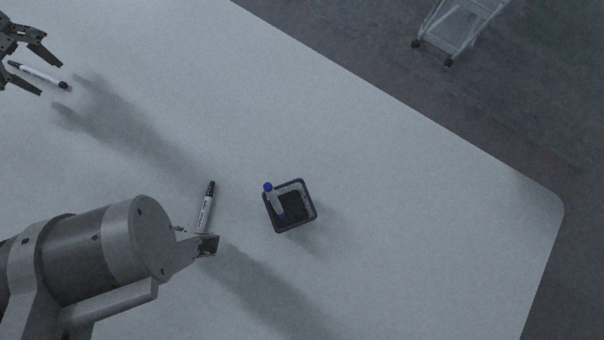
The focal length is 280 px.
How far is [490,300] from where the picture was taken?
22.37 inches

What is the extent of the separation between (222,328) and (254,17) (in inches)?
26.86

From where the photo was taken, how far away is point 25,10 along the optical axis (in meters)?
0.645

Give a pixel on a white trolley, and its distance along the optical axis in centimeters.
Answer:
[460,15], 167.4 centimeters

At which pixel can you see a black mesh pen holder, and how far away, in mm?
(295, 207), 581 mm

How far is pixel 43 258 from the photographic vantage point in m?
0.154

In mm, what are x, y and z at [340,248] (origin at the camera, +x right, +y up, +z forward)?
(77, -159, 571)

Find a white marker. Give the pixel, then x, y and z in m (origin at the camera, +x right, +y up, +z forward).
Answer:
(47, 78), at (-0.535, 0.192, 0.595)

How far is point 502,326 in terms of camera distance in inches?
21.98

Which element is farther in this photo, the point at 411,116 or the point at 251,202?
the point at 411,116

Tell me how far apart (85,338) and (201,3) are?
731 mm

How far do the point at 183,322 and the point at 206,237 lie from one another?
0.205m

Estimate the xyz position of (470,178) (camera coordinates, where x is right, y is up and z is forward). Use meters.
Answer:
(0.374, -0.018, 0.628)

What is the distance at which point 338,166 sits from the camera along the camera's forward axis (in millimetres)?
612

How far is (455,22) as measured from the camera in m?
1.660

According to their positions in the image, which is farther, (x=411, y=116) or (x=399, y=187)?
(x=411, y=116)

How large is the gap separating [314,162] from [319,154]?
0.87 inches

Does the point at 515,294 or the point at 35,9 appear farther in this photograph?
the point at 35,9

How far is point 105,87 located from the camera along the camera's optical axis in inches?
24.24

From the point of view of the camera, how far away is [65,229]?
0.532 feet
